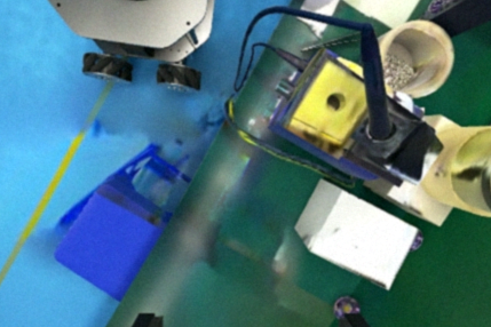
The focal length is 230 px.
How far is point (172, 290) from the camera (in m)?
0.395
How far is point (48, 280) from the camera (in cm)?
116.6
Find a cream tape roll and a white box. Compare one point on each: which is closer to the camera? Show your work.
Cream tape roll: at (490, 189), depth: about 22.1 cm
White box: at (381, 241), depth: about 30.8 cm
Compare the depths: 22.1 < 30.8
Answer: cream tape roll
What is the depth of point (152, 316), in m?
0.094
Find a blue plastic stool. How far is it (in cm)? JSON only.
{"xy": [111, 266], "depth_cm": 68.3}
